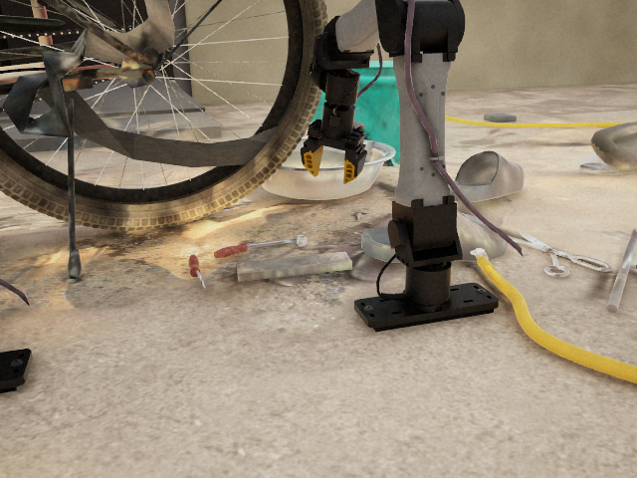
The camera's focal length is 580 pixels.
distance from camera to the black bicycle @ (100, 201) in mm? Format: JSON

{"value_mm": 1130}

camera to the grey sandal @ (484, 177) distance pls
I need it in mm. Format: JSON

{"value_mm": 1412}

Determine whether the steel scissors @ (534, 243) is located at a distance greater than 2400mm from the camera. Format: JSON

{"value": false}

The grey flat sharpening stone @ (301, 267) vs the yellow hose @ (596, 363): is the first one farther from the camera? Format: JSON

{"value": true}

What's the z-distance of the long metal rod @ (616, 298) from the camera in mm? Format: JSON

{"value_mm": 837}

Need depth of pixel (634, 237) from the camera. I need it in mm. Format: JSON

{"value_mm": 1070}

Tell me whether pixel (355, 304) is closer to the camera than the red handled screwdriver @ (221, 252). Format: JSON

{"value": true}

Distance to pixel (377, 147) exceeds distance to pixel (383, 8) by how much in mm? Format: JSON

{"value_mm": 758}

